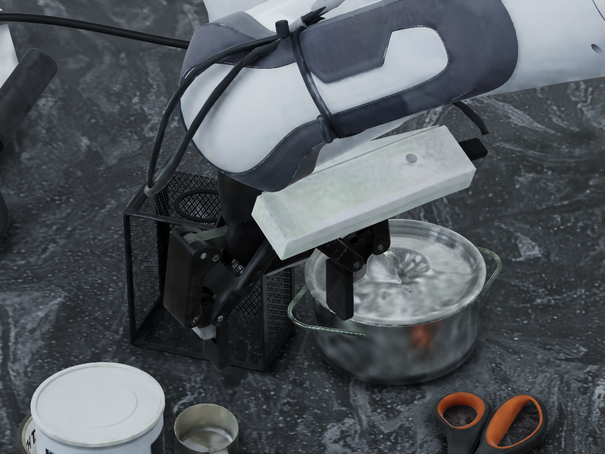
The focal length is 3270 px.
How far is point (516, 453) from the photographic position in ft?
6.993

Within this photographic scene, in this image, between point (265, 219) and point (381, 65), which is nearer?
point (381, 65)

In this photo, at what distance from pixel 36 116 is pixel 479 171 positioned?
346 millimetres

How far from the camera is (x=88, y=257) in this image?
2.337 meters

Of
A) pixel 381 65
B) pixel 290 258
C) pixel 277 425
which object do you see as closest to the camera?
pixel 381 65

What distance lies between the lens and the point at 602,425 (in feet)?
7.102

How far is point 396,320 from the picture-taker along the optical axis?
7.116 feet

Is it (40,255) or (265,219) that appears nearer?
(265,219)

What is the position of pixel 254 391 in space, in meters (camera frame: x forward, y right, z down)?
(2.203, -0.033, 0.111)

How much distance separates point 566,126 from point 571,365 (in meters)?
0.301

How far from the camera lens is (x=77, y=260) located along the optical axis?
233.4 centimetres

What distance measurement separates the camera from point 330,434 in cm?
216.2

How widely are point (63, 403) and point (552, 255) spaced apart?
0.535 m

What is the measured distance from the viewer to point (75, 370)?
6.337ft

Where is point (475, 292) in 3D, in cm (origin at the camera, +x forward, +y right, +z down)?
(219.3, 11.6, 4.4)

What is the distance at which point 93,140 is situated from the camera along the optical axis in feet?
8.084

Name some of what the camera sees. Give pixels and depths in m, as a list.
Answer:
- silver round container [362,350]: 2.192 m
- black open frame box [135,338]: 2.248 m
- scissors [490,434]: 2.144 m

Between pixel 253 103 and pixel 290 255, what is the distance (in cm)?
15.8
